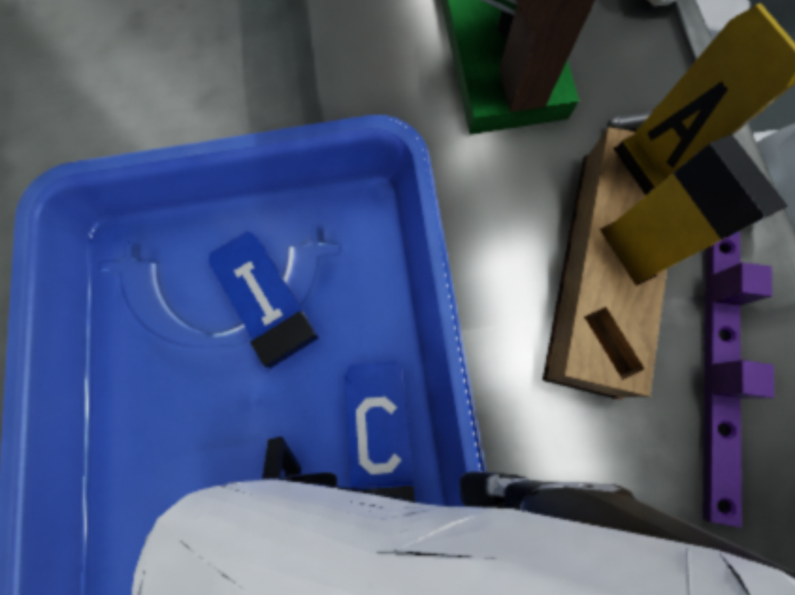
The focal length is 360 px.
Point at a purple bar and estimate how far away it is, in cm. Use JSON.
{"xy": [720, 479], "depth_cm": 20.1}
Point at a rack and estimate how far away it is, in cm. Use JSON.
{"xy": [622, 337], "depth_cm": 19.6}
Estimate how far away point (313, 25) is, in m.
0.28
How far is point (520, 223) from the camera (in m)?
0.24
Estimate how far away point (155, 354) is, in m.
0.23
